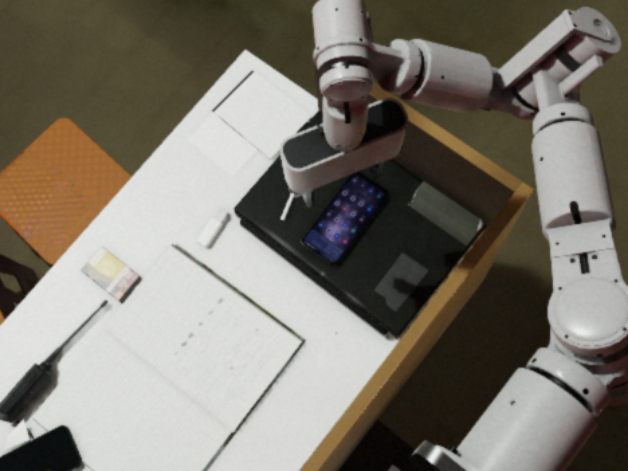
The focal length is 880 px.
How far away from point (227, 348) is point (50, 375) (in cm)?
31.0

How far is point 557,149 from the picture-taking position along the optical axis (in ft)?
3.162

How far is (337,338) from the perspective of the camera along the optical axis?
1.510 metres

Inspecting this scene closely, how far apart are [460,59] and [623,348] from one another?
36.5 cm

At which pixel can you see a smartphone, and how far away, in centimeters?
(332, 236), 151.2 centimeters

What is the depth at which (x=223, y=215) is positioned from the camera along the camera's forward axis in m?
1.570

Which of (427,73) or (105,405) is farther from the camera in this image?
(105,405)

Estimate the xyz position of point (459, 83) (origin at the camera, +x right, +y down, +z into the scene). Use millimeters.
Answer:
(166, -173, 1015)

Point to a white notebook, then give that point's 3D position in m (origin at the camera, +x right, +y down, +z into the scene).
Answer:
(160,346), at (-0.263, 0.191, 1.505)

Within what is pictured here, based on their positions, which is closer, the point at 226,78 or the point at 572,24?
the point at 572,24

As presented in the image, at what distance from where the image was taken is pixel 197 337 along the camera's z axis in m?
1.507

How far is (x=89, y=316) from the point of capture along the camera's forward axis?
60.59 inches

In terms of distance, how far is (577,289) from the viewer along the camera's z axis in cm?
89.3

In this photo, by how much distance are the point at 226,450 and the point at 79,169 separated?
81.3cm

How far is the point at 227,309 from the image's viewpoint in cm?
152.0

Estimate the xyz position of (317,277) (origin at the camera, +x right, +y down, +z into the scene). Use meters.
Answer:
(0.005, 0.071, 1.515)

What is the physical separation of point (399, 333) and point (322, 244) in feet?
0.642

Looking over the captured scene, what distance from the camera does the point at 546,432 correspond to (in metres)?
0.865
